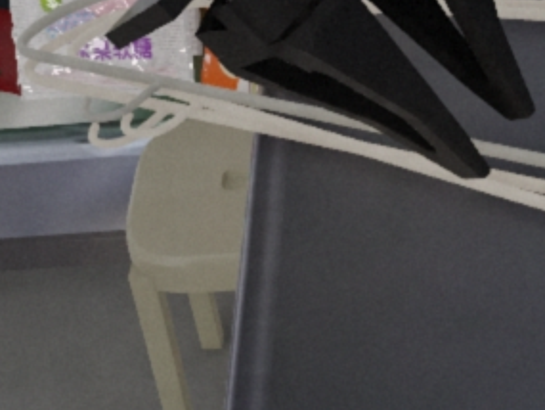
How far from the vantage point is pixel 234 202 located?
4.906 feet

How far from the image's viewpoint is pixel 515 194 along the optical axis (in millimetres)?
485

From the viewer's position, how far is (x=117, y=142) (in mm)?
553

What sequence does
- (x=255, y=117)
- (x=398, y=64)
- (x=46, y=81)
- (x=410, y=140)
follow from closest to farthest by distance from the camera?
(x=398, y=64), (x=410, y=140), (x=255, y=117), (x=46, y=81)

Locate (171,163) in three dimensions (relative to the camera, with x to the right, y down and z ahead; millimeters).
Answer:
(-121, -49, 1562)

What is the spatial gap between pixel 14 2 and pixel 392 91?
152.9cm

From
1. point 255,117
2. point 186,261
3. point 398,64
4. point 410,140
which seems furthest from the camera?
point 186,261

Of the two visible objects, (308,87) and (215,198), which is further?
(215,198)

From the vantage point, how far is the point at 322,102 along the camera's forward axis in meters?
0.368

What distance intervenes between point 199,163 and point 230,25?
122.8 centimetres

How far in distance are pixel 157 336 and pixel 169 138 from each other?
0.244 meters

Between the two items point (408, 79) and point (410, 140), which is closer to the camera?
point (408, 79)

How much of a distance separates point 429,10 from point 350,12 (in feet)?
0.213

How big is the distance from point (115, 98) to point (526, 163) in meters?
0.189

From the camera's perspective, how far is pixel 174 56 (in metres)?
1.775

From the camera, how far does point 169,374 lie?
1581 mm

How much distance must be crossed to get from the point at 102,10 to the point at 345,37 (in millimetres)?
1473

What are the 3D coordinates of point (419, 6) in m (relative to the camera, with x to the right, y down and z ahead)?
(0.044, -0.059, 0.379)

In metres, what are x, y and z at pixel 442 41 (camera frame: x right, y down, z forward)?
(0.050, -0.048, 0.376)

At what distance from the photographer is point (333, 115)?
0.528 metres

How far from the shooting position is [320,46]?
1.042ft

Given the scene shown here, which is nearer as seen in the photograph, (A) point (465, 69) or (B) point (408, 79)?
(B) point (408, 79)

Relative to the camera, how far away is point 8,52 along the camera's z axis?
181.1 cm
